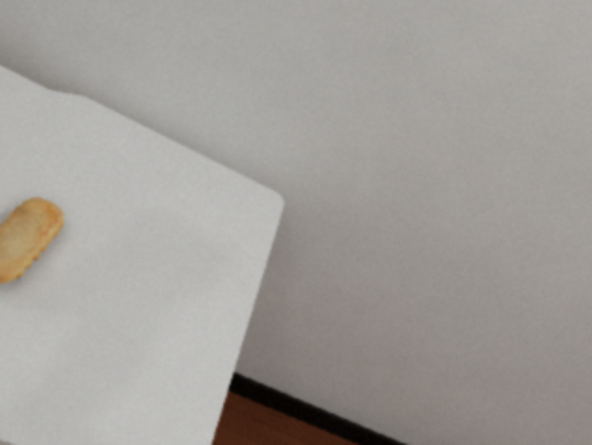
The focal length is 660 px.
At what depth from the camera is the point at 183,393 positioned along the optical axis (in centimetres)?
93.2

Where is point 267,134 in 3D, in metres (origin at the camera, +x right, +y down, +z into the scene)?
(-0.050, -0.155, 1.186)

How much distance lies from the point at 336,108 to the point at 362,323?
22.84 inches

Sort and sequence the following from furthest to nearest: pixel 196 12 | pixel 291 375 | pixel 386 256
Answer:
pixel 291 375 → pixel 386 256 → pixel 196 12

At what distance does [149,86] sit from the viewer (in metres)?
1.163

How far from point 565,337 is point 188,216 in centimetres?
85.5

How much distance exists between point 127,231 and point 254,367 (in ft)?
2.548

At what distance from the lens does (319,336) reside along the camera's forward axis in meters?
1.574

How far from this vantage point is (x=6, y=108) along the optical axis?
1.094 meters

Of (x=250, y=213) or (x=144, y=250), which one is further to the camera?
(x=250, y=213)

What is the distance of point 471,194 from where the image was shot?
3.897 ft

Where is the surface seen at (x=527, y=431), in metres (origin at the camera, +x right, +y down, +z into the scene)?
(0.603, 0.542, 1.692)

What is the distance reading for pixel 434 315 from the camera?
1442 millimetres

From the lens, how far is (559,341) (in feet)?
4.667

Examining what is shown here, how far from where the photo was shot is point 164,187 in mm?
1142

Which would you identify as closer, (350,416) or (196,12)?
(196,12)

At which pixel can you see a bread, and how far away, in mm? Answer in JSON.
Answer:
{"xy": [25, 231], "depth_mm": 937}

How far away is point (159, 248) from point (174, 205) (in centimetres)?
9.6
